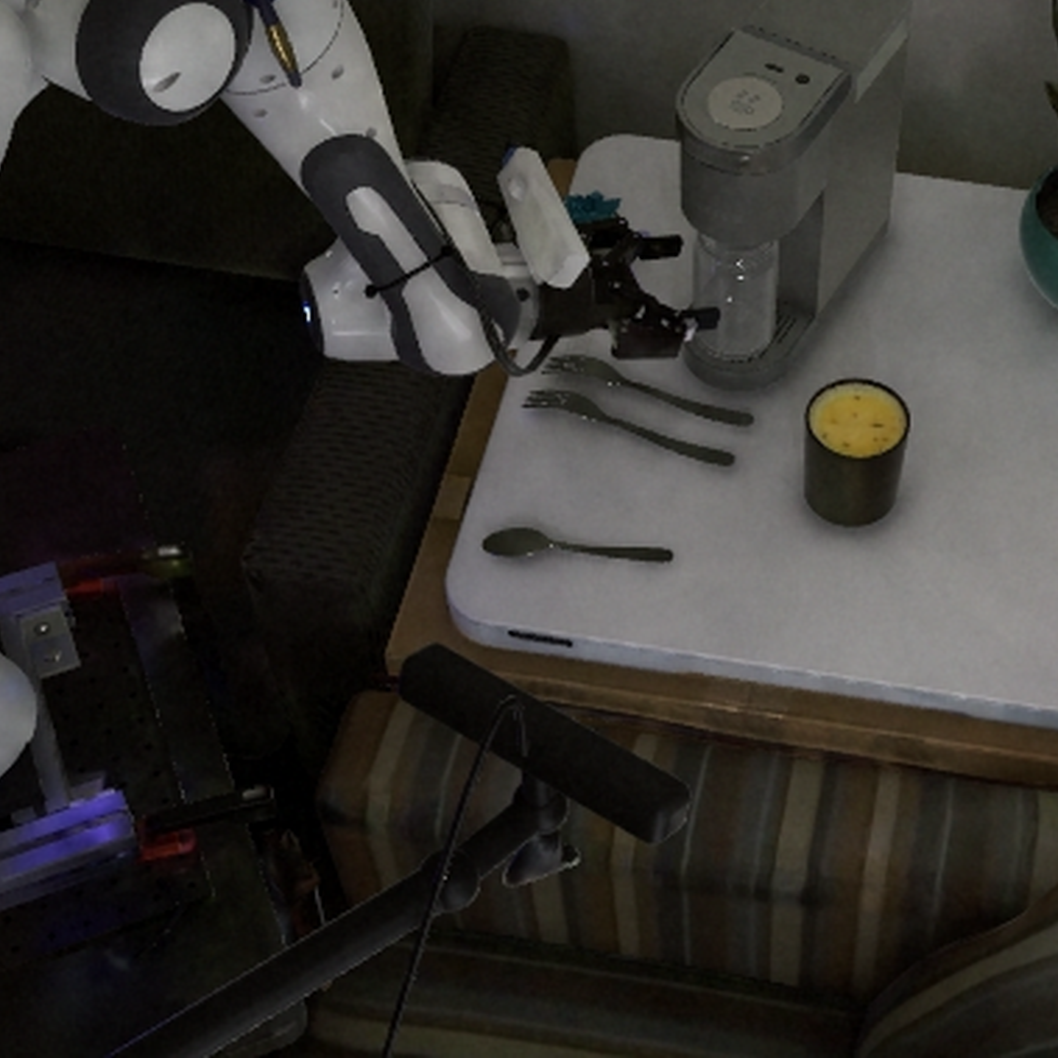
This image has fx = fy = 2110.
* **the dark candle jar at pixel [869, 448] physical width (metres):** 0.08
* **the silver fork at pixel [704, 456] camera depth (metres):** 1.87
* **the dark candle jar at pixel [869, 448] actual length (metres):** 0.13
